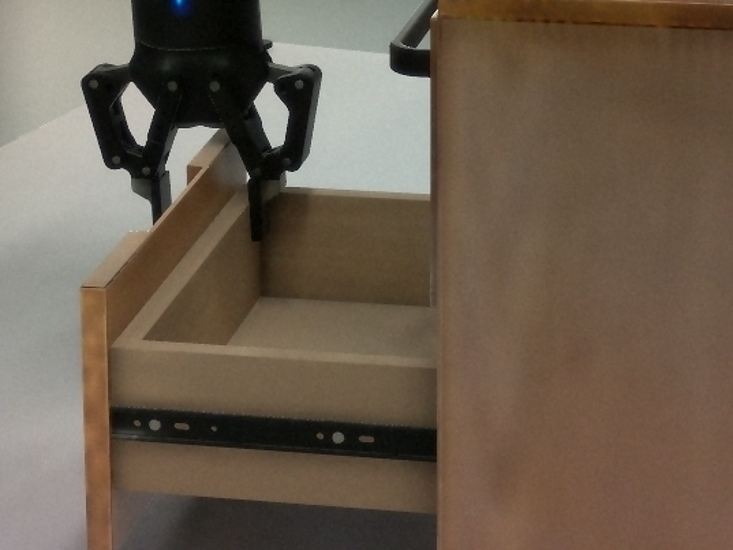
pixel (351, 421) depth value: 1.48 m
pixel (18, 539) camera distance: 1.60 m
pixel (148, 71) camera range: 1.71 m
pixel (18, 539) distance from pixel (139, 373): 0.15 m
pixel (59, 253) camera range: 2.06 m
